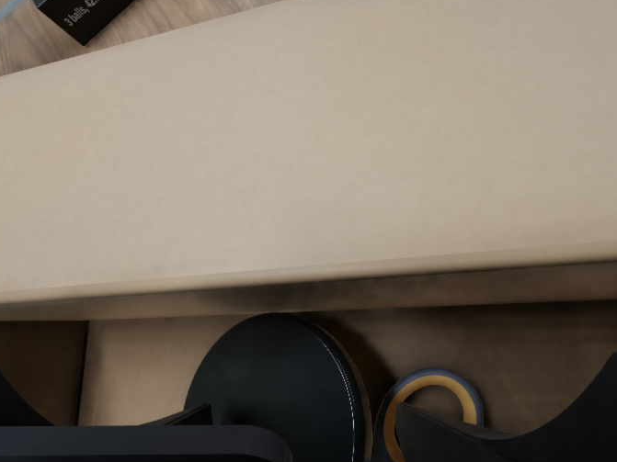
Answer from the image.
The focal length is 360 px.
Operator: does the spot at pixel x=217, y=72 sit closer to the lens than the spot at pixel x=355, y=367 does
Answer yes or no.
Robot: Yes.
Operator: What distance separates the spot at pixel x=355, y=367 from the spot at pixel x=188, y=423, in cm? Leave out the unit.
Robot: 6.5
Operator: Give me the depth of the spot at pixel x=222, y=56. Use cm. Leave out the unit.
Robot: 11.9
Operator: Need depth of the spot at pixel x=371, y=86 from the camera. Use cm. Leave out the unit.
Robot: 9.3
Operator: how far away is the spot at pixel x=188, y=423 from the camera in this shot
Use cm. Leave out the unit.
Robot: 12.0
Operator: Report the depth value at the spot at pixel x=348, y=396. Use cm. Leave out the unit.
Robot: 13.6
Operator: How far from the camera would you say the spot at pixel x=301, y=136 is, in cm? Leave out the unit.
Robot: 9.2
